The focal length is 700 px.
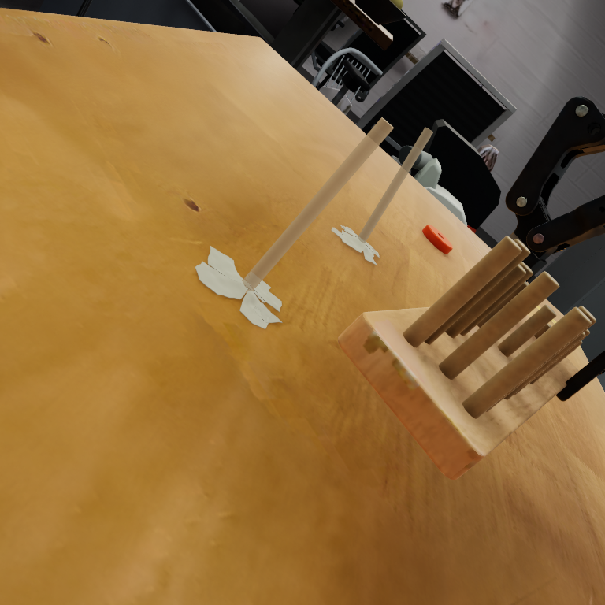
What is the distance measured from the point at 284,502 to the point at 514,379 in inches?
3.44

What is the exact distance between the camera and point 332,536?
9.33 inches

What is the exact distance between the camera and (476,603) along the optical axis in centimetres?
26.9

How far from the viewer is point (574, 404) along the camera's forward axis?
0.645 meters

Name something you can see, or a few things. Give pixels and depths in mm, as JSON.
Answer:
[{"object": "wooden peg board", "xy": [474, 375], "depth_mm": 232}]

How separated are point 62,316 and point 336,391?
0.455ft

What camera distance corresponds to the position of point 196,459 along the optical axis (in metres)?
0.217

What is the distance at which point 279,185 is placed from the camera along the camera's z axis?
0.503 m

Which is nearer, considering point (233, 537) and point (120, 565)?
point (120, 565)

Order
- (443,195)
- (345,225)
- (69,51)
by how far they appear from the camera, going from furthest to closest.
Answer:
(443,195), (345,225), (69,51)

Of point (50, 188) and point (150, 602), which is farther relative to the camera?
point (50, 188)

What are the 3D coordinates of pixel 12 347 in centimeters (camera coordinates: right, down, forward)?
(-8.2, 1.3, 19.8)

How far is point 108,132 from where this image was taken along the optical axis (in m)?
0.358

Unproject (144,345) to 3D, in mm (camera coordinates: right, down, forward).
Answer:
(-55, 15, 243)

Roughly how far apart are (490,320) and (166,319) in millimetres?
122

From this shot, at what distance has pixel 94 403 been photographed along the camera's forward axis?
20.4 centimetres

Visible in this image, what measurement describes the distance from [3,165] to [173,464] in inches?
5.40

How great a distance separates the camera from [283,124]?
661mm
